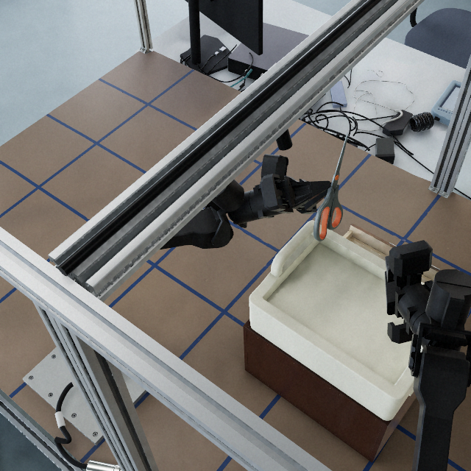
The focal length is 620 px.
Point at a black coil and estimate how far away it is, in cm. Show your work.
Location: (427, 119)
Edges: (419, 113), (424, 130)
Size in pixels = √((424 − 419)² + (130 − 113)²) = 18 px
Physical size ≈ 6.0 cm
Depth = focal length × physical size ÷ size in pixels = 620 × 6.0 ÷ 18 = 206.7 cm
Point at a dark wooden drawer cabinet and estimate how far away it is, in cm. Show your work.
Location: (291, 378)
Edges: (242, 326), (395, 428)
Size in pixels = √((395 − 242)² + (428 − 326)²) = 184 px
Physical size ≈ 36.1 cm
Depth = focal length × physical size ÷ size in pixels = 620 × 36.1 ÷ 184 = 121.6 cm
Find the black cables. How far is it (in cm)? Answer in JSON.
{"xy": [308, 115], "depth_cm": 201.4}
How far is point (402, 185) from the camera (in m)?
1.819
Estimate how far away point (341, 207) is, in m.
1.135
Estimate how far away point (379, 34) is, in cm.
80.5
